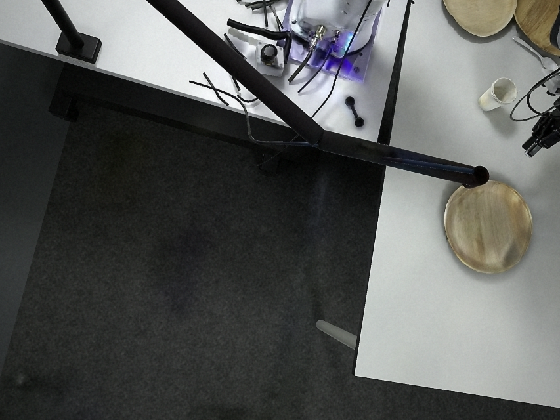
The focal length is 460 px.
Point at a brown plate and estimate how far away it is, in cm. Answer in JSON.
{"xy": [471, 226], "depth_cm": 128.1}
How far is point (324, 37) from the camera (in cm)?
121.3
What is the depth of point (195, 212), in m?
1.890
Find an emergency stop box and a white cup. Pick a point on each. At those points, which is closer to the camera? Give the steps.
Emergency stop box: at (272, 54), depth ≈ 112.8 cm
White cup: at (506, 92), depth ≈ 129.0 cm
Comparison: 112.8 < 129.0
Closer: emergency stop box
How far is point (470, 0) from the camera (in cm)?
137.7
